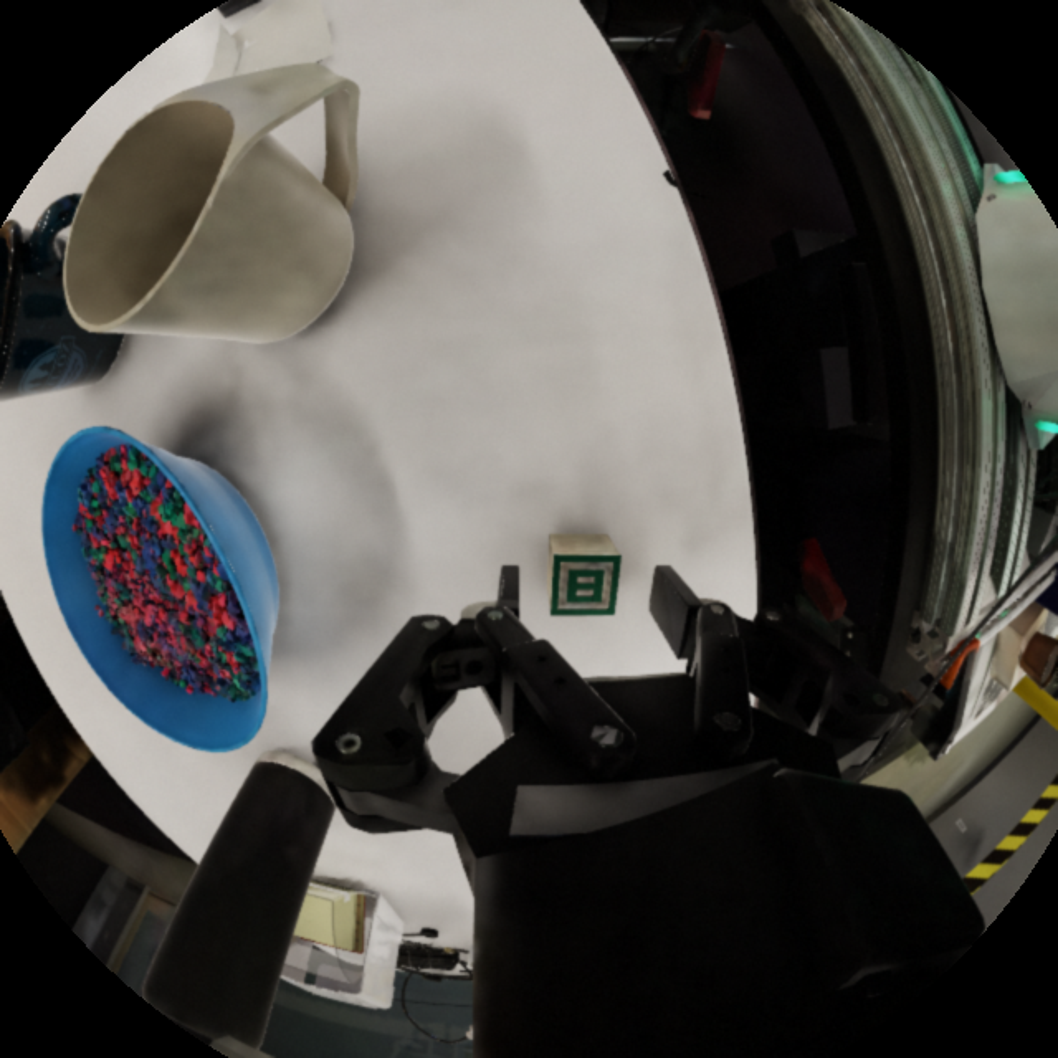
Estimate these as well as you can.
> Width across the letter cube block near (594, 576), please. (in centimeters) Return JSON.
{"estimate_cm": 3.0}
> I'm wondering how far the letter cube block near (594, 576) is from the plastic box near (367, 924). (in centimeters) Return JSON.
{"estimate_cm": 45.4}
> How far does the camera sit from the letter cube block near (594, 576)? (in centimeters) Return JSON.
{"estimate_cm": 17.1}
